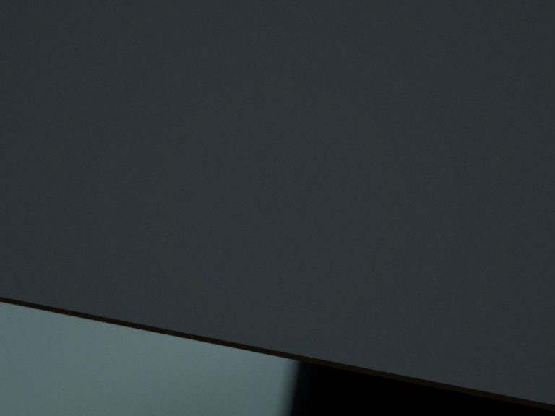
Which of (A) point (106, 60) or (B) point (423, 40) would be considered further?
(A) point (106, 60)

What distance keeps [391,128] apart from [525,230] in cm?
34.3

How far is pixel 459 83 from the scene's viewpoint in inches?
47.76

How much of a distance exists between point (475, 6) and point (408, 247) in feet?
1.708

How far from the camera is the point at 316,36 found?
1242 millimetres

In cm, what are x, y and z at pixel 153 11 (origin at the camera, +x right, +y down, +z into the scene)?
(-24.7, -39.3, 130.7)

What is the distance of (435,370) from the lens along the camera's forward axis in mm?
1565

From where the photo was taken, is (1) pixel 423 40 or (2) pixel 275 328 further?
(2) pixel 275 328

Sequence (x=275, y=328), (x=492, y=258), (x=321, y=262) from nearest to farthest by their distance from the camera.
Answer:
(x=492, y=258) < (x=321, y=262) < (x=275, y=328)

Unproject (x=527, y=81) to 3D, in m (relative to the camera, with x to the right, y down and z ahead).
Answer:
(0.450, -0.227, 1.179)

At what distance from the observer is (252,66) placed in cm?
130.8

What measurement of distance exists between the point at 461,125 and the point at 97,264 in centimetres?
98.0

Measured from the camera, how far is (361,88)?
49.95 inches

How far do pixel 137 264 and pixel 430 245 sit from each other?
730 mm

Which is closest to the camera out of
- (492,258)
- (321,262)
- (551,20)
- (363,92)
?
(551,20)

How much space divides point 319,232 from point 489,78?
49.3cm

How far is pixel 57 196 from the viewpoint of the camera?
63.63 inches

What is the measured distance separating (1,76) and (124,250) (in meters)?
0.499

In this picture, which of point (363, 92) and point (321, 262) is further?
point (321, 262)

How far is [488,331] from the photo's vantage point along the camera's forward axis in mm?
1467

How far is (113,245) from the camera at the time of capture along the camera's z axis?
1.646 metres

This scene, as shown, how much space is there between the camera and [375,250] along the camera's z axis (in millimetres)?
1443

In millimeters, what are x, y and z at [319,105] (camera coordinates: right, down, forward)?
(83, -205, 1311)
